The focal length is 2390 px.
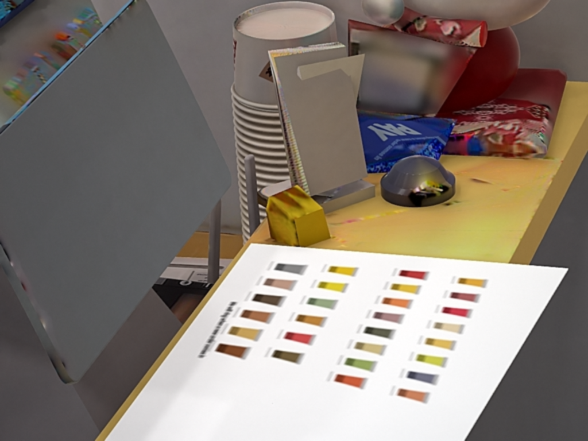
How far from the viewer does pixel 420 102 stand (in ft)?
7.761

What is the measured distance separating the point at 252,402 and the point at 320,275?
0.234 metres

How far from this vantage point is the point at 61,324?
1784mm

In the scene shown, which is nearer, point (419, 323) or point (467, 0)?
point (419, 323)

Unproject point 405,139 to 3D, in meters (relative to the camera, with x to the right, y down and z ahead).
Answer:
(0.109, -0.079, 2.333)

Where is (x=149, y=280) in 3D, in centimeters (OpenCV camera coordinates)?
(-11.6, 4.8, 192.1)

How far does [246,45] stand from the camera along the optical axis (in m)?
2.496

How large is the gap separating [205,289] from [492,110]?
34.1cm

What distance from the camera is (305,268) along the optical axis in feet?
7.057

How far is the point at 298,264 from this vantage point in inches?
85.02

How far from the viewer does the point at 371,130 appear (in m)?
2.335

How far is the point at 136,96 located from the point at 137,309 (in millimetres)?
198

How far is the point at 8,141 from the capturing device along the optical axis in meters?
1.793

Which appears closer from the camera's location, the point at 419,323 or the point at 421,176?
the point at 419,323

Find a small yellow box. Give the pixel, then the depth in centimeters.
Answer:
(286,222), 218.9 centimeters

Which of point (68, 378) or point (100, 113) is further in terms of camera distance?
point (100, 113)

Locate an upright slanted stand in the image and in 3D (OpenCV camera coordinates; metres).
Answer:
[313, 73], at (0.018, -0.137, 2.234)

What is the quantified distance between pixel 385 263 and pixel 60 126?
40.5cm

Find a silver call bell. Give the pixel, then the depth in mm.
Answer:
(409,186), 2260 mm

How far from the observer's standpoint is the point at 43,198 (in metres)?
1.813
